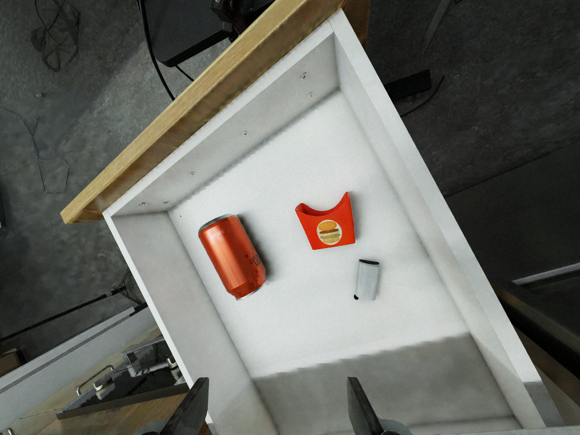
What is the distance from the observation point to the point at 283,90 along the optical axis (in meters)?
0.21

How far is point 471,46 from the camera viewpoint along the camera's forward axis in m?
0.74

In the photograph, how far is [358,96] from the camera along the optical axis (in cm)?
19.5

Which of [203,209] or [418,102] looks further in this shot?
[418,102]

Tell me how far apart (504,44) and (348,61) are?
104.7 cm

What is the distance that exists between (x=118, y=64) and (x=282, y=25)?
179.7 centimetres

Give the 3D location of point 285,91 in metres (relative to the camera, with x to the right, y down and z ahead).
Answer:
(-0.005, -0.140, 0.212)

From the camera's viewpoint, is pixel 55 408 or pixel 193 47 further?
pixel 55 408

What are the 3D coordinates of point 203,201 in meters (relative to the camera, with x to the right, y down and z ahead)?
(-0.157, -0.028, 0.345)

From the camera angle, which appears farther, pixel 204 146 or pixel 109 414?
pixel 109 414

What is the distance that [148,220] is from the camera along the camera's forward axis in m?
0.33

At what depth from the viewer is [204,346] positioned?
1.037 feet

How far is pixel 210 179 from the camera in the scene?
33.5cm

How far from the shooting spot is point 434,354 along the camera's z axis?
26.5 cm

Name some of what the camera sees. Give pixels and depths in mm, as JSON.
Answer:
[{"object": "light grey flattened cylinder", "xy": [367, 276], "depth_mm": 262}, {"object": "red soda can", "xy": [226, 229], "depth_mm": 274}]

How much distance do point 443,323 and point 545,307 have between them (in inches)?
3.83

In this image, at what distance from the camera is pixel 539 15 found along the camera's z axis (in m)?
0.68

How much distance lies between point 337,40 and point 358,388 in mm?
261
